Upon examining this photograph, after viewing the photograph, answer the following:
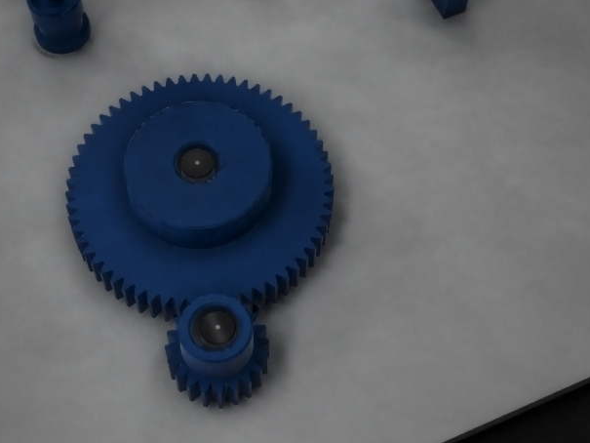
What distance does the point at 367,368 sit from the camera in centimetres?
24.6

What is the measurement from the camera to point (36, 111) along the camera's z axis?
27.4 cm

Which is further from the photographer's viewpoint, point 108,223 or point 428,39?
point 428,39

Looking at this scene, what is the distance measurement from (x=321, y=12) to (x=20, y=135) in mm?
85

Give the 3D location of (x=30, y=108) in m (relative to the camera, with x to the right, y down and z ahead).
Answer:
(-0.067, -0.028, 0.275)

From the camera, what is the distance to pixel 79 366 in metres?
0.244

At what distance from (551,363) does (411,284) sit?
0.036 m

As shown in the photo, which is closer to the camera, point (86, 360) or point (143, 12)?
point (86, 360)

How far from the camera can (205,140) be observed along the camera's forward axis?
0.248m

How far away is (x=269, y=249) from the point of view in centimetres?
24.8

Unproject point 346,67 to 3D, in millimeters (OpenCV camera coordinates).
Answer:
(13, -40, 283)

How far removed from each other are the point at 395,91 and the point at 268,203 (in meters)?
0.051

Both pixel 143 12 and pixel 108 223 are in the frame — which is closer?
pixel 108 223

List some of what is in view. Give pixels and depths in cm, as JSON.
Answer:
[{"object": "large blue gear", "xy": [165, 217], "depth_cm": 23.9}, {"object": "small blue gear", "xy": [226, 368], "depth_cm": 22.8}, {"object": "stepped blue cylinder", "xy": [66, 22], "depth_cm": 27.2}]

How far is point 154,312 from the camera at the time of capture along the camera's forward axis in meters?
0.248

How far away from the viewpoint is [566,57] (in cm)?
28.6

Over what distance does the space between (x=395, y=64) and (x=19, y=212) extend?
0.337 ft

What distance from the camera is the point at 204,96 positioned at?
0.872 ft
